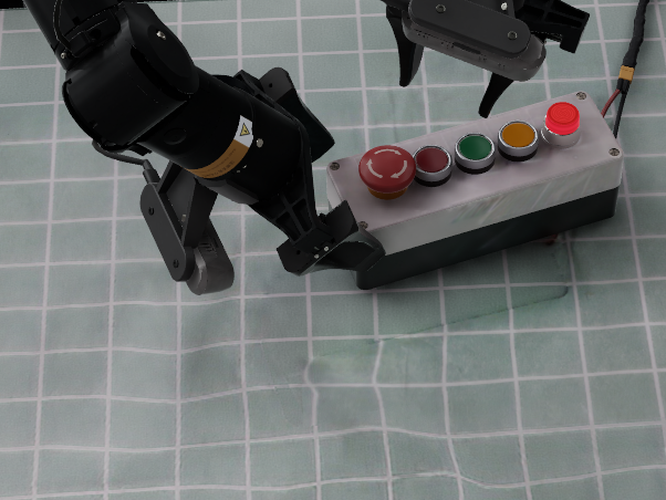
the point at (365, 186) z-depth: 137 cm
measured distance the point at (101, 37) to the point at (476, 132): 32 cm
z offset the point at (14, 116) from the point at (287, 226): 22 cm
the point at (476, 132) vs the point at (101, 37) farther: The point at (476, 132)
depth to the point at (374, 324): 138 cm
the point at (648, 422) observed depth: 132 cm
